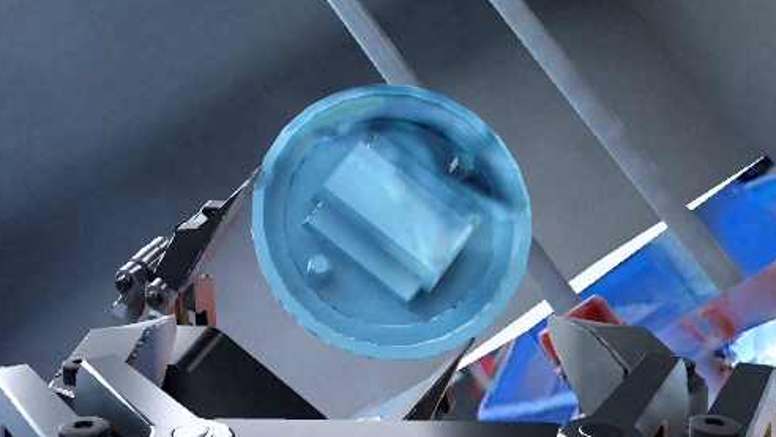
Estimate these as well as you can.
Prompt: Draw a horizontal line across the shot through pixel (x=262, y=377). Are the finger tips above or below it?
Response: Above.

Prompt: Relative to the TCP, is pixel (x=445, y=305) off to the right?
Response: Yes.

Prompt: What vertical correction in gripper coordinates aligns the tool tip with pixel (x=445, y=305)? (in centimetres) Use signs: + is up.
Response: -1.6

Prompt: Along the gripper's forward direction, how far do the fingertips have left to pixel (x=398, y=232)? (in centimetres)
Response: 5.9

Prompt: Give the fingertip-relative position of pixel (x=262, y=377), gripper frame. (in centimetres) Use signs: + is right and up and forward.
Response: (-3.2, -5.8, 11.9)

